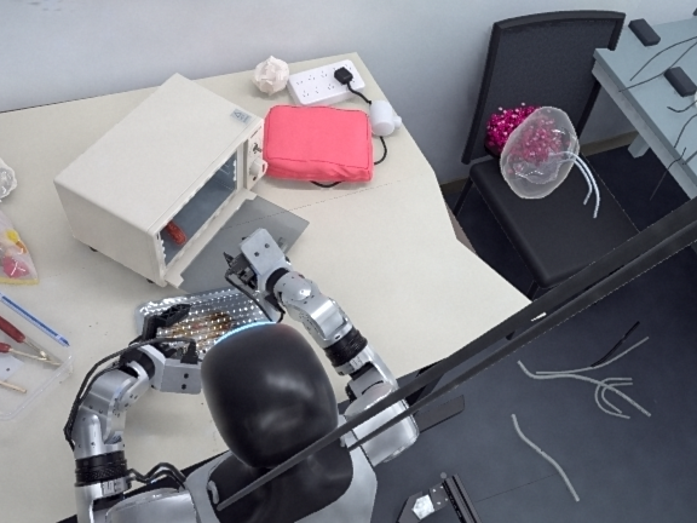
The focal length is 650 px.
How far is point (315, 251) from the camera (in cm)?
123.2
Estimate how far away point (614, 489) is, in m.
1.945
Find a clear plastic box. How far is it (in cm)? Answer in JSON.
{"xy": [27, 373], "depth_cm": 99.3}
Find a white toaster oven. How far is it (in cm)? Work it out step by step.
Location: (144, 183)
Edge pixels: (130, 268), (249, 112)
Size in the image = sqrt((249 - 130)**2 + (268 - 112)**2) = 196 px
Actual size ~ 32.9 cm
Distance from the camera = focal length * actual size / size in the image = 650 * 32.9 / 196 = 109.1 cm
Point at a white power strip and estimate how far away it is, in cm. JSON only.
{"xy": [327, 86], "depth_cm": 142.3}
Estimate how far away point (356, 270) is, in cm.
123.1
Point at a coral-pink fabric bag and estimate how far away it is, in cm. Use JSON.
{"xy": [322, 128], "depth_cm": 129.2}
